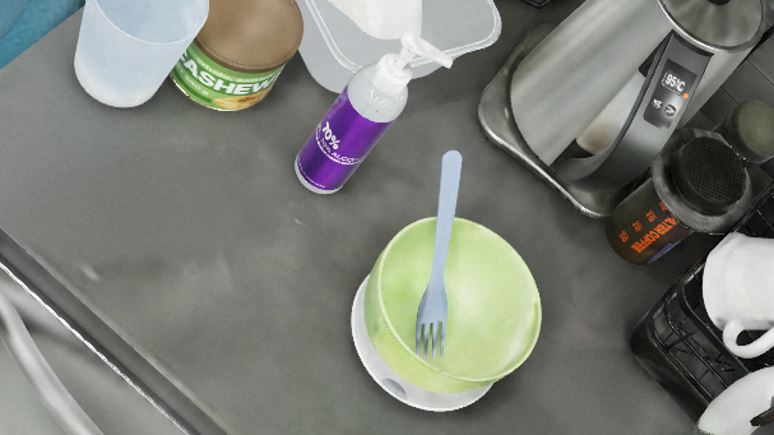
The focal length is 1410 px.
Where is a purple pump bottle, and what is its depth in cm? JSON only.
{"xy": [366, 123], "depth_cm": 110.5}
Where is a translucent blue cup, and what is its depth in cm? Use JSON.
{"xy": [123, 37], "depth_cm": 105.3}
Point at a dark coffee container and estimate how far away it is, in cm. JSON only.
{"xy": [682, 184], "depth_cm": 122.1}
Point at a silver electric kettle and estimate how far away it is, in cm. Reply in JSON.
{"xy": [584, 82], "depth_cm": 122.2}
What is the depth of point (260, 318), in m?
1.146
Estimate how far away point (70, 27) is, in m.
1.169
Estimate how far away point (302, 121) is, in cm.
123.3
